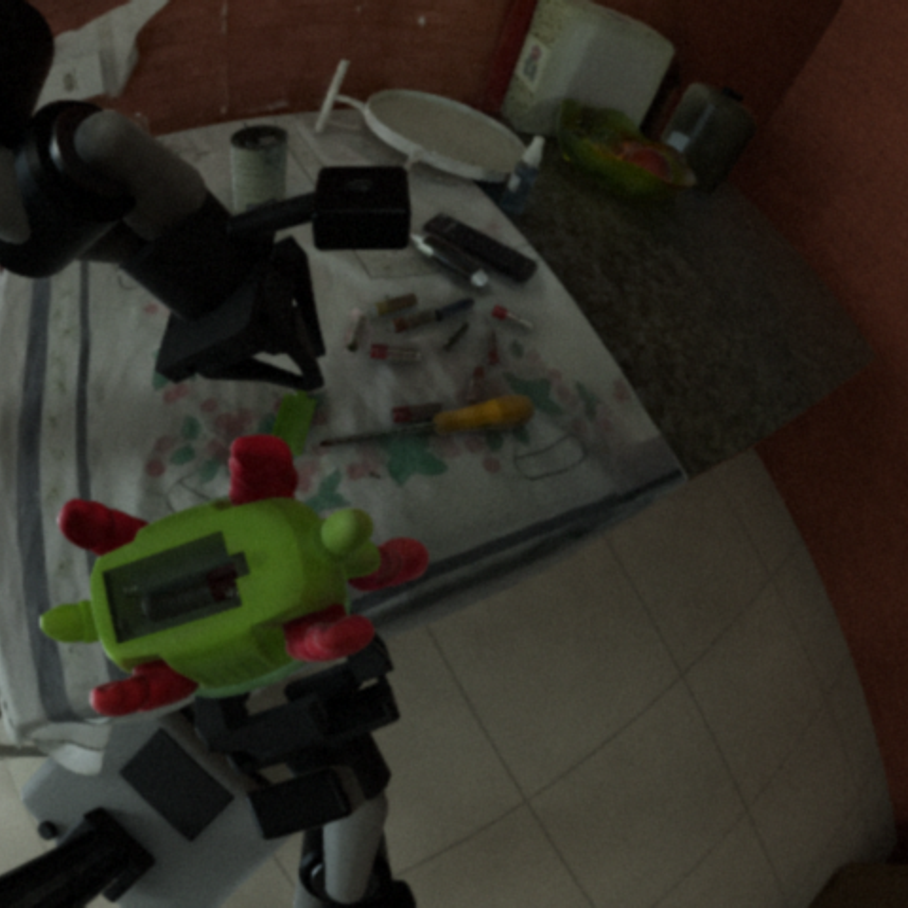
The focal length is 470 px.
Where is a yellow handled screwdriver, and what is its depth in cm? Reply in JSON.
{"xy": [496, 411], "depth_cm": 42.3}
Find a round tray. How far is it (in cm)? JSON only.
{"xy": [407, 114], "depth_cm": 67.0}
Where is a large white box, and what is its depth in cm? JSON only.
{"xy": [591, 70], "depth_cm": 68.1}
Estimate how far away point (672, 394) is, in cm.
53.1
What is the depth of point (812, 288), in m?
0.875
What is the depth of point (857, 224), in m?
0.998
